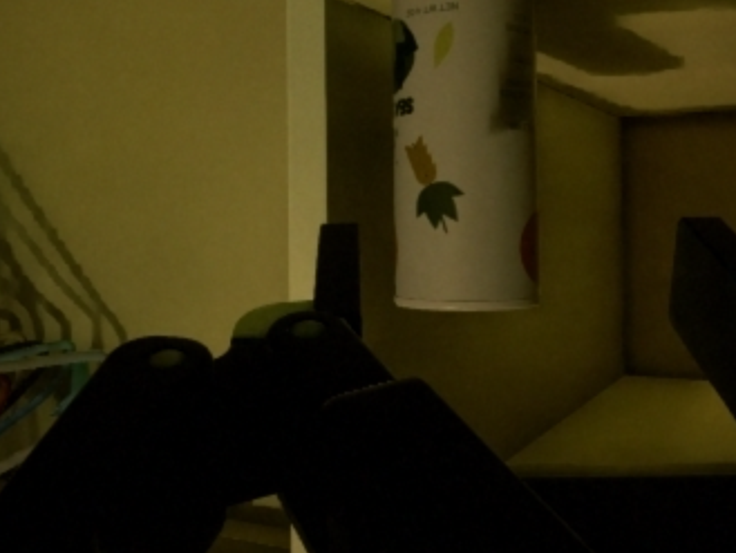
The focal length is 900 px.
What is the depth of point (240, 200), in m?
0.77
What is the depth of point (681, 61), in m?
0.39
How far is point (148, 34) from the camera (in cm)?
81.6
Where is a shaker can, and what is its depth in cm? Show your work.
Position in the image: (466, 30)
Edge pixels: (394, 138), (536, 136)
Span in pixels = √((536 - 394)² + (138 - 136)²) = 142 px
True span ≈ 3.8 cm
Depth = focal length · true span / span in pixels = 900 · 3.8 / 142 = 24.1 cm
